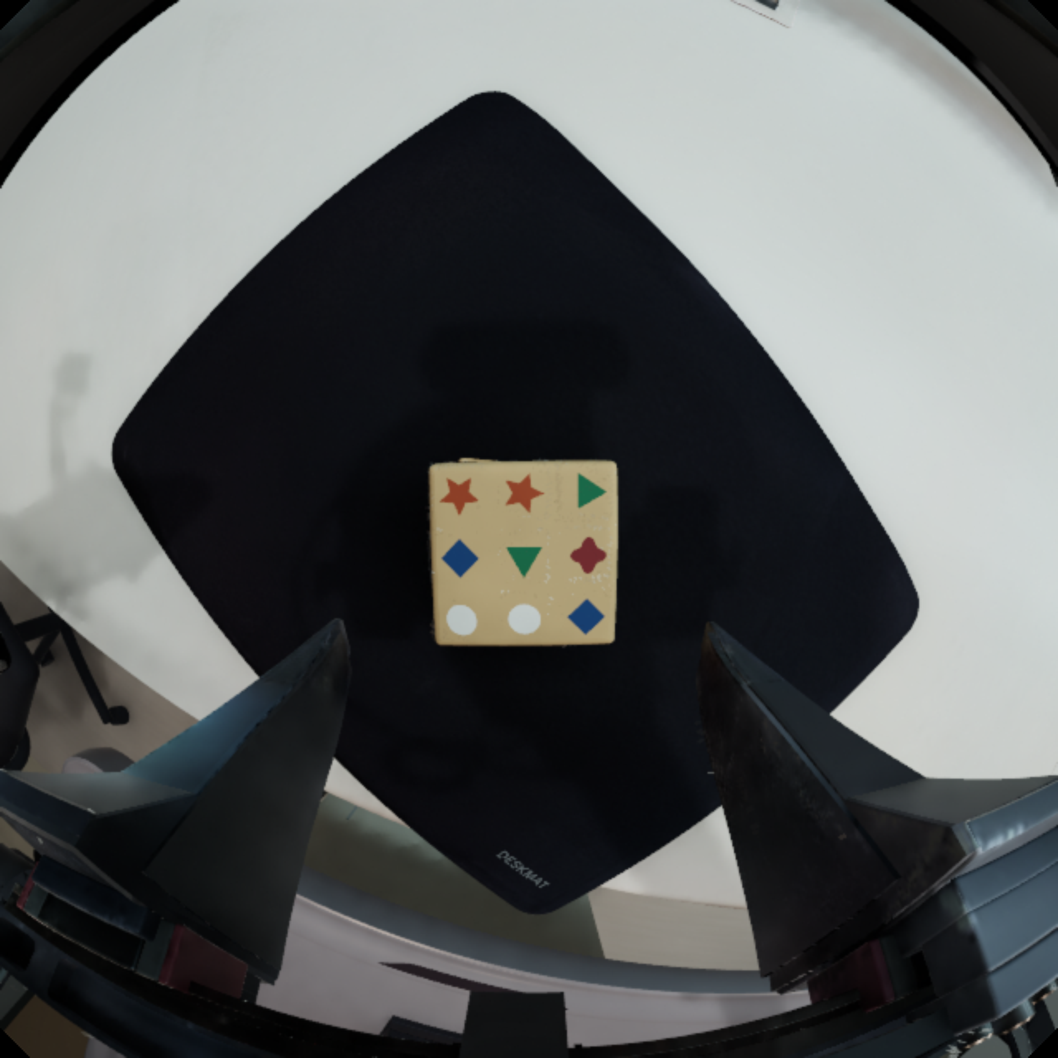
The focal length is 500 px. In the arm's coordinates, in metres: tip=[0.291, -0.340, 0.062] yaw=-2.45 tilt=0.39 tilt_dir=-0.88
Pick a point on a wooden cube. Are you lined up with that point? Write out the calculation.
Wooden cube: at (539, 529)
Going straight down, the gripper lands at: (522, 603)
Offset right in the image ≈ 0.006 m
Offset up in the image ≈ 0.023 m
Image right, in the arm's axes = (cos(yaw), sin(yaw)) = (cos(-2.45), sin(-2.45)) = (-0.770, -0.638)
Image up, in the arm's axes = (-sin(yaw), cos(yaw)) = (0.638, -0.770)
Move = offset right * image right + offset up * image up = 0.006 * (-0.770, -0.638) + 0.023 * (0.638, -0.770) = (0.010, -0.022) m
Goal = tip + move = (0.291, -0.340) + (0.010, -0.022) = (0.301, -0.362) m
Length of the move = sqrt(0.010^2 + (-0.022)^2) = 0.024 m
Lined up (within 0.02 m)? 0.024 >= 0.02, so no
